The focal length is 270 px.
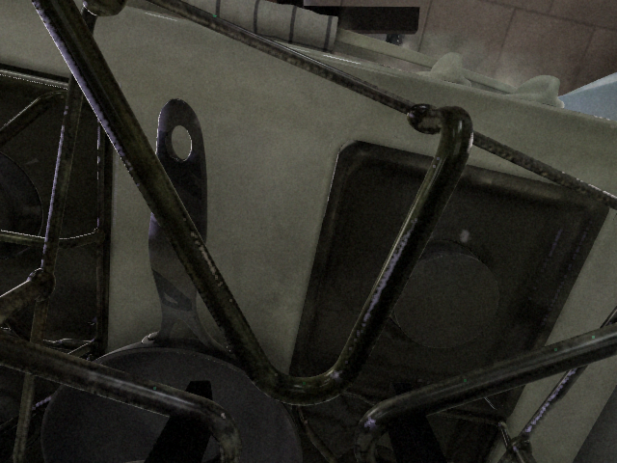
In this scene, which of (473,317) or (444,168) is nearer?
(444,168)

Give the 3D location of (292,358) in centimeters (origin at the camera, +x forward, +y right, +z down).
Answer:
(25.3, -1.5, 11.7)

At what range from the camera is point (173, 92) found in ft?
0.64

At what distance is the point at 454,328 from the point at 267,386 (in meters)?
0.21

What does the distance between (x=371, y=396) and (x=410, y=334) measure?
0.08m

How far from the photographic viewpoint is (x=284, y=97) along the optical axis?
0.19m

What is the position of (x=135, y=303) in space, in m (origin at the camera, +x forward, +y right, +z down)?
(0.237, -0.149, 0.062)

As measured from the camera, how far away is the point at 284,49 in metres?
0.08

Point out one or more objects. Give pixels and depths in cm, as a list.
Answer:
- burner cap (458, 287): 22.4 cm
- grate (130, 144): 6.1 cm

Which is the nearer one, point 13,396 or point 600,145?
point 600,145

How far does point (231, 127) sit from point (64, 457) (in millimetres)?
307

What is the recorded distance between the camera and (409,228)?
2.62 inches

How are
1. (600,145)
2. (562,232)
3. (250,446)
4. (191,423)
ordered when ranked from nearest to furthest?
1. (191,423)
2. (600,145)
3. (562,232)
4. (250,446)

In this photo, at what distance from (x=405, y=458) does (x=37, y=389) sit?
37.7cm

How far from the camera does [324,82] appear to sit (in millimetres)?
187

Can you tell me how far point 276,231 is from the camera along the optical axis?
223 millimetres

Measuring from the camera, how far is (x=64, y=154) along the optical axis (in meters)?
0.09

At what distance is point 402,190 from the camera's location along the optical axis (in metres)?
0.24
